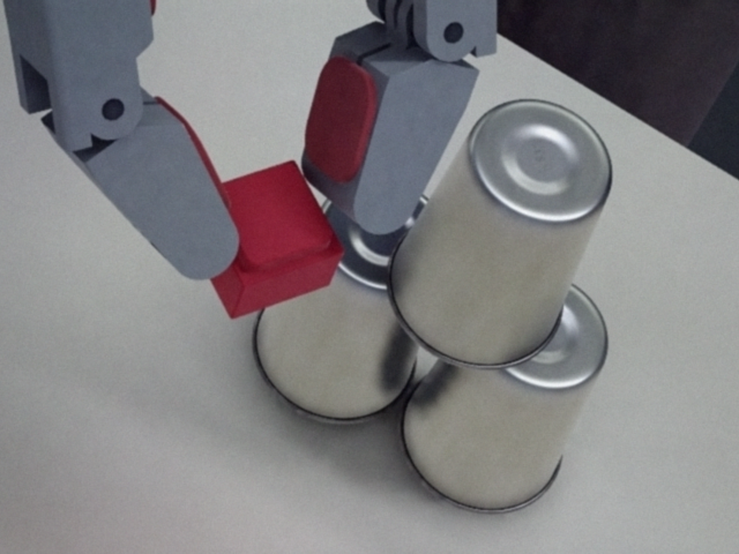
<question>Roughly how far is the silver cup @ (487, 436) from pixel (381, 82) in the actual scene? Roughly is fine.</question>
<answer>Estimated: 23 cm.</answer>
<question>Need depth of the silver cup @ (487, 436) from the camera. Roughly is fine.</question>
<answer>It's about 87 cm away.</answer>
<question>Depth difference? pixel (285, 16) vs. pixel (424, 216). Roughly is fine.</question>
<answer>Pixel (285, 16) sits 18 cm further back.</answer>
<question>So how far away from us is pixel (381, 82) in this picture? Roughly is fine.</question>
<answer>Depth: 68 cm.</answer>
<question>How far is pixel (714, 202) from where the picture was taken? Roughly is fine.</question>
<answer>Somewhere near 100 cm.</answer>
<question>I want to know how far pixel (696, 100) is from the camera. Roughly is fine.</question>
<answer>It's 133 cm away.</answer>
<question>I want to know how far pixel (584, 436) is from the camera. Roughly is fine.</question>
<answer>It's roughly 93 cm from the lens.</answer>
